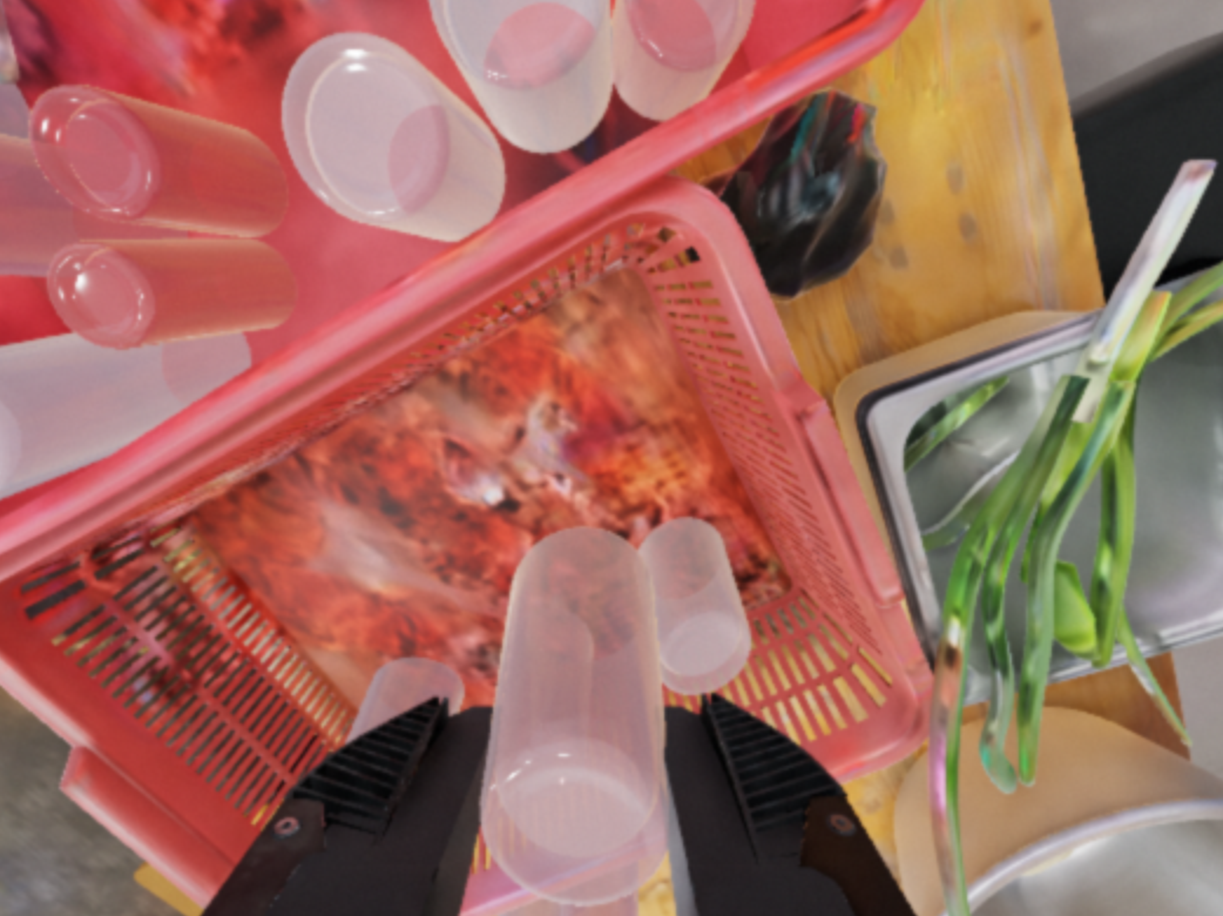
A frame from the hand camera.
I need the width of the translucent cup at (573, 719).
0.05 m
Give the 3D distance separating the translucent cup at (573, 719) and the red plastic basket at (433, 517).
0.23 m
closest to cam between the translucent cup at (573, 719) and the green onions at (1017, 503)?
the translucent cup
